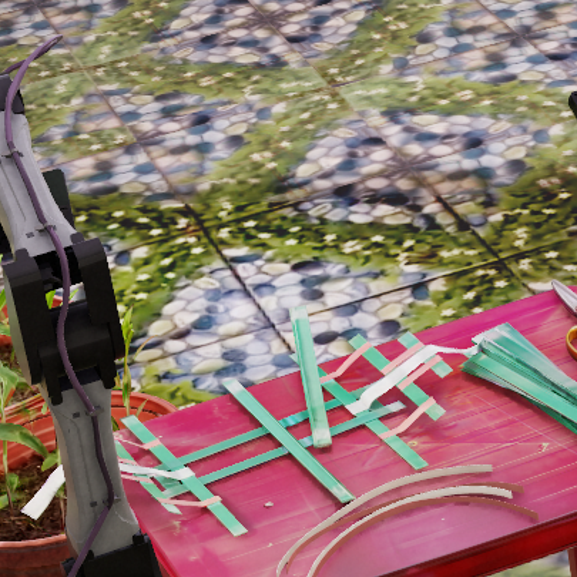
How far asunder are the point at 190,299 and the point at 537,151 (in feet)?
2.42

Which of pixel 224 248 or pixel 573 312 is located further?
pixel 224 248

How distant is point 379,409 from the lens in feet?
9.15

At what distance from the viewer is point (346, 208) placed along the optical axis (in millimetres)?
4350

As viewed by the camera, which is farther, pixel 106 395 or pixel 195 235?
pixel 195 235

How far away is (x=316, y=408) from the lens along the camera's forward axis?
2.80 meters

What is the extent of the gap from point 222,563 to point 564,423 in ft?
1.40

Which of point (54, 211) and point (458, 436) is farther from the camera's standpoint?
point (458, 436)

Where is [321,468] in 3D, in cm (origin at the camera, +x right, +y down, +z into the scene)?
(3.6, 19.6, 268.7)

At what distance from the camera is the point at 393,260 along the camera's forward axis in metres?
4.17

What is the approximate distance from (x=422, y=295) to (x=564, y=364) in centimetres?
123.0

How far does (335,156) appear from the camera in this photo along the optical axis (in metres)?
4.54

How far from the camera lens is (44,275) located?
2.18 meters

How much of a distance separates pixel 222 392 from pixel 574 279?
24.42 inches

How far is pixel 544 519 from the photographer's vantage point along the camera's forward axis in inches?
100.79

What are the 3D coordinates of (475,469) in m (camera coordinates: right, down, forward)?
(0.202, 0.196, 2.652)

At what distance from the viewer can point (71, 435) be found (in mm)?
2257
